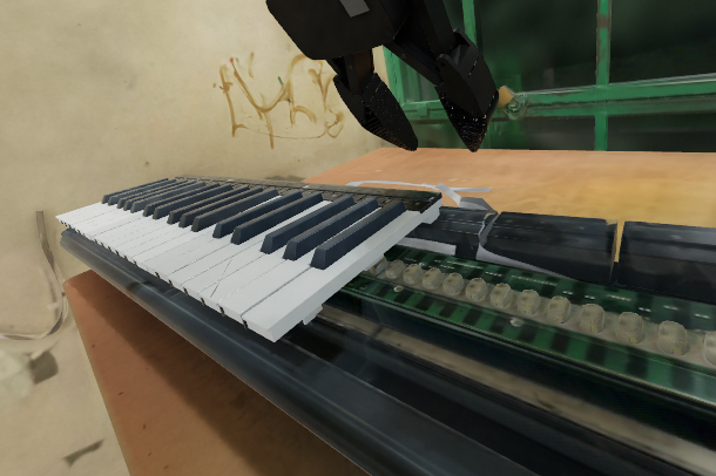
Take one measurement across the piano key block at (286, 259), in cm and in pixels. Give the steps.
Physical size ≈ 18.1 cm
Edge pixels: (203, 305), (417, 190)
Apparent size = √((417 − 203)² + (305 − 190)²) = 243 px
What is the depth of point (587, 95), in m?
0.586
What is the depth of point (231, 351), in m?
0.201
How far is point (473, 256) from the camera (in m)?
0.260
